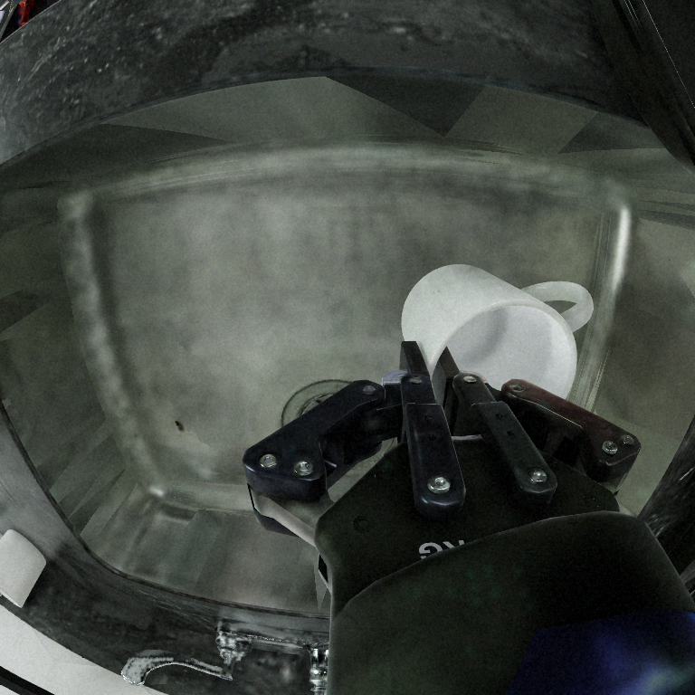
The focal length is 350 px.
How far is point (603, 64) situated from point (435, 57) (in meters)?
0.076

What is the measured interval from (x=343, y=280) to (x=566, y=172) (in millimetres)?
209

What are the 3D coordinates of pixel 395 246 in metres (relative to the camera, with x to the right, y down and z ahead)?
(0.038, -0.079, 0.266)

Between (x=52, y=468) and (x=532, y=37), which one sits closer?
(x=532, y=37)

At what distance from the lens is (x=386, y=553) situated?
0.065m

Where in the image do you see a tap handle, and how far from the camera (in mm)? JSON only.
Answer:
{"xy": [152, 661], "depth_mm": 209}

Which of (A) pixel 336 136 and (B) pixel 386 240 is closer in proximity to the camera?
(A) pixel 336 136

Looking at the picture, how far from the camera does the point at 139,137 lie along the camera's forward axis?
15.0cm

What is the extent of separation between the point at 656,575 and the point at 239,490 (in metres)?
0.419

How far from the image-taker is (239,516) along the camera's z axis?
0.368 metres

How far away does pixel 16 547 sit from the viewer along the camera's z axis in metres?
0.260

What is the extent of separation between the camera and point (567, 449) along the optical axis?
11.2 centimetres

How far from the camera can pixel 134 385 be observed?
332 millimetres

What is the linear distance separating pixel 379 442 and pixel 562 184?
25.6 cm

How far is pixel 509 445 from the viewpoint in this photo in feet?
0.283

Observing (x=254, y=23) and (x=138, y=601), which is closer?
(x=254, y=23)

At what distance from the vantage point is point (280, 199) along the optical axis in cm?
25.2

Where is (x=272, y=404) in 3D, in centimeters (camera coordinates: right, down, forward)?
(-7.3, 5.6, 33.7)
